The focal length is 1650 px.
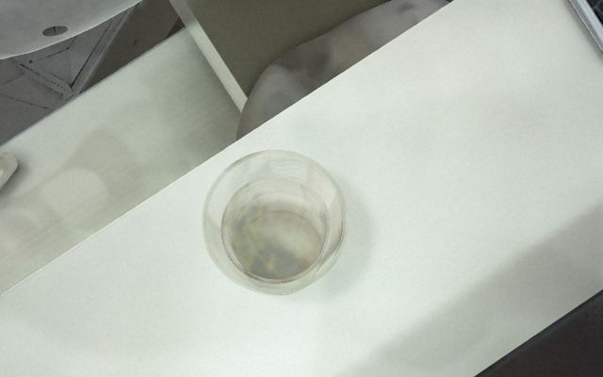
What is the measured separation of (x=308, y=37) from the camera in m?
1.10

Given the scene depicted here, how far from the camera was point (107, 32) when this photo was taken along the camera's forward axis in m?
1.84

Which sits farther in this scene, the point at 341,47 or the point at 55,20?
the point at 341,47

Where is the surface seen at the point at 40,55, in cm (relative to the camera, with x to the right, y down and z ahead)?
(-29.1, -14.9, 183.7)

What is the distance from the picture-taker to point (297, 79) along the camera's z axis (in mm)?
1082

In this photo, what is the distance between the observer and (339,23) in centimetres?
110.7

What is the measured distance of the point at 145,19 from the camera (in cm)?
190.8

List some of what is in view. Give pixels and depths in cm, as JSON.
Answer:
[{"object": "small clear cup", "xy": [270, 238], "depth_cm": 85.4}]

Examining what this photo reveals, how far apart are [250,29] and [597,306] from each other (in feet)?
1.22

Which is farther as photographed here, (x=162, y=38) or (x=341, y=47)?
(x=162, y=38)

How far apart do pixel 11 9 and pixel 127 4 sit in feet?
0.15

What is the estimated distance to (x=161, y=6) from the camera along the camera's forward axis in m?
1.94

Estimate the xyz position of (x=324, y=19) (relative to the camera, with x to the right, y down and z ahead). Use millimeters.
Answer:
(16, -114, 1108)

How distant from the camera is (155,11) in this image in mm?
1932

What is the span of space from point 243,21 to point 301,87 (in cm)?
6.7

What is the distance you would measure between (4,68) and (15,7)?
1213 mm

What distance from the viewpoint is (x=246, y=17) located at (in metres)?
1.11

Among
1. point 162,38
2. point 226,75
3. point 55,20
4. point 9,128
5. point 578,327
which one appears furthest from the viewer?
point 162,38
